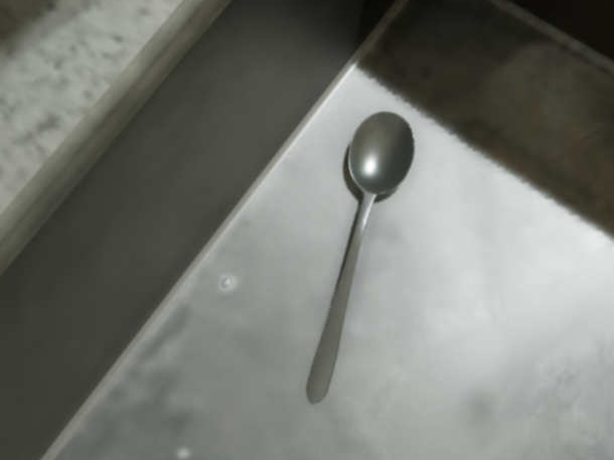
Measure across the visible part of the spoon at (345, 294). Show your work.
Actual size ≈ 16.3 cm
Edge pixels: (319, 401), (391, 112)
Size in the image = √((391 - 319)² + (401 - 112)²) = 298 px
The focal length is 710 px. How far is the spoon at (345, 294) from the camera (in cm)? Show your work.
Depth = focal length · actual size / size in the image = 710 · 16.3 / 298 = 38.8 cm
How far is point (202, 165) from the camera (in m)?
0.339
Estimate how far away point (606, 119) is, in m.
0.399
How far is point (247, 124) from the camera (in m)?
0.353
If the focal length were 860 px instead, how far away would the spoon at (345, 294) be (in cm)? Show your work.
Depth = focal length · actual size / size in the image = 860 · 16.3 / 298 = 47.0 cm
